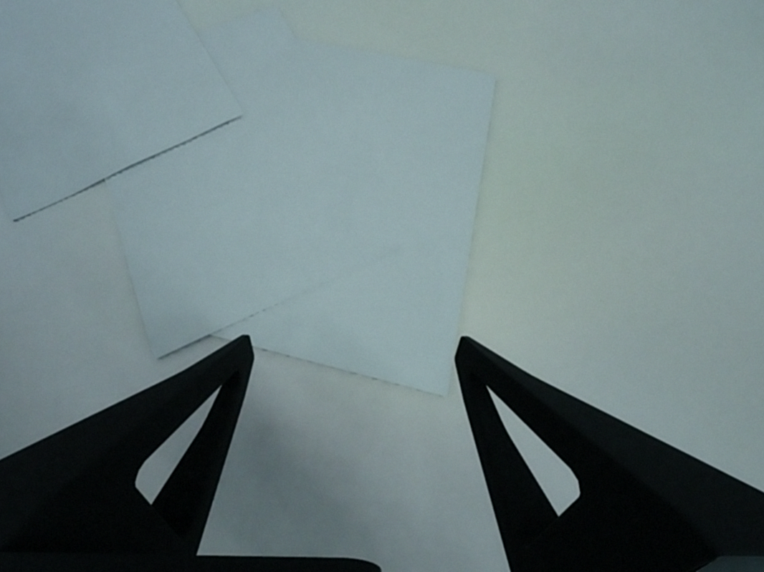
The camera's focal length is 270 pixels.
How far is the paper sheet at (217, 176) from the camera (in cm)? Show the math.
Real size ≈ 21.1 cm
Edge pixels: (116, 223), (342, 119)
Size in the image = √((342 - 116)² + (223 - 119)²) = 249 px
Depth = focal length · real size / size in the image = 270 · 21.1 / 249 = 22.9 cm
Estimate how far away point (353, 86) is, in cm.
25.4
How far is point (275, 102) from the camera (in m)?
0.25
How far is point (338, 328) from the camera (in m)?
0.20
